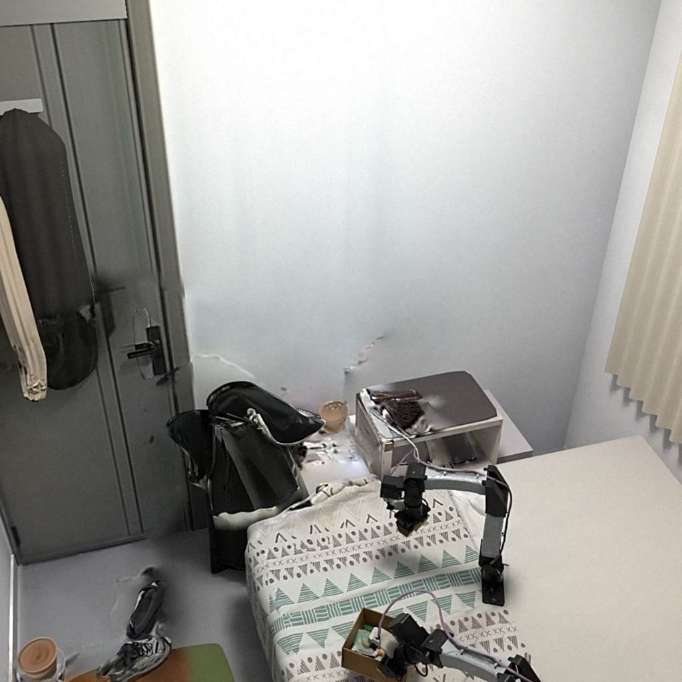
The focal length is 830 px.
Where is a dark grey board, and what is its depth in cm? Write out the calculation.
Location: (465, 405)
Edges: (369, 415), (484, 392)
Span in the image = √((484 − 369)² + (415 − 392)²) = 117 px
Physical span ≈ 45.3 cm
Distance = focal length × physical span ÷ span in the image = 830 × 45.3 ÷ 117 = 321.4 cm
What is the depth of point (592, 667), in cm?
244.7
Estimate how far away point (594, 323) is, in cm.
350.6
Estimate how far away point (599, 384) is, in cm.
354.3
